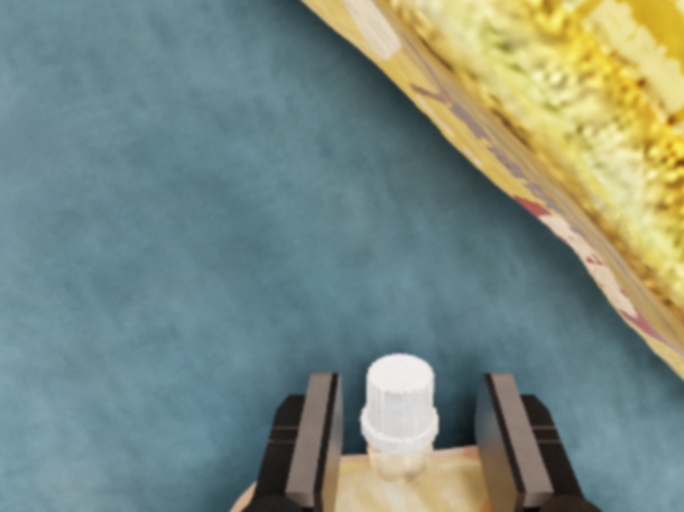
What depth would a depth sensor at the camera report for the spot at (280, 98)?

around 0.129 metres

How far does the spot at (554, 383) lie from the point of view of this shot?

around 0.139 metres

Camera-to-spot at (156, 264) range?

around 0.139 metres

how far between the spot at (192, 329) and the spot at (554, 383)

around 0.099 metres

Measure how far the spot at (280, 98) and the spot at (334, 94) are from each other.

around 0.013 metres

Which has the larger depth value, the spot at (459, 53) or the spot at (192, 329)?

the spot at (192, 329)

If you measured straight from the spot at (221, 426) to the spot at (459, 53) with a ruler, what would you get?

around 0.116 metres

Where along the depth axis is the spot at (221, 426), counting from the camera?

around 0.148 metres

